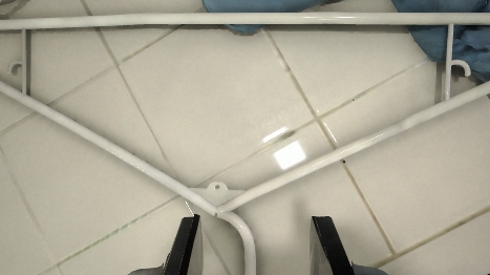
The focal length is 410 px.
What distance separates the white clothing hanger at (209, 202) from the camera? 11.5 inches
How far is the spot at (14, 225) from where the fingertips are? 9.7 inches
Is the separation between the spot at (367, 202) and the tool tip below 10 inches? Answer yes or no. Yes
Gripper aimed at the white clothing hanger, within 1.4 inches? Answer yes or no. No
